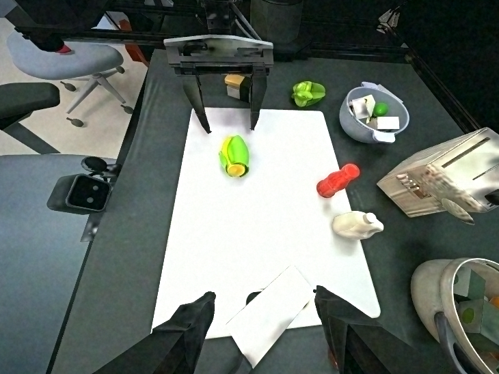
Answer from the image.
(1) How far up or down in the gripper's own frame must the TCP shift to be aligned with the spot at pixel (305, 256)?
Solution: Down by 2.5 in.
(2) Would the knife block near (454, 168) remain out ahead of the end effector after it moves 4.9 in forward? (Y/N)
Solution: N.
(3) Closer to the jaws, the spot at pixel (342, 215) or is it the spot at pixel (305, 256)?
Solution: The spot at pixel (305, 256).
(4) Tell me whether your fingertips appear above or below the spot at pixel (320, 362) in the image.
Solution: Above.
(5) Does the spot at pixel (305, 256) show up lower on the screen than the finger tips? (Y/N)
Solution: N.
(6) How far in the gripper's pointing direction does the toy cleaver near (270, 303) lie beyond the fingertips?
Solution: 3.4 in.
